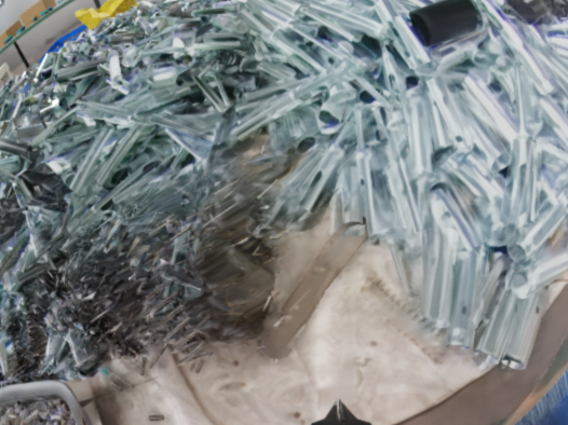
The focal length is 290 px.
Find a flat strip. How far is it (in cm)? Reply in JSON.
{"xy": [324, 276], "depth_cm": 21.3}
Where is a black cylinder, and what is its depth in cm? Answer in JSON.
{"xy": [450, 13], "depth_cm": 16.6}
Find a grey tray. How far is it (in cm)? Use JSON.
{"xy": [43, 388], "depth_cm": 12.8}
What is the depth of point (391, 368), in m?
0.182
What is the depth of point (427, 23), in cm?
17.4
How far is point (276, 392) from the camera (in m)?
0.174
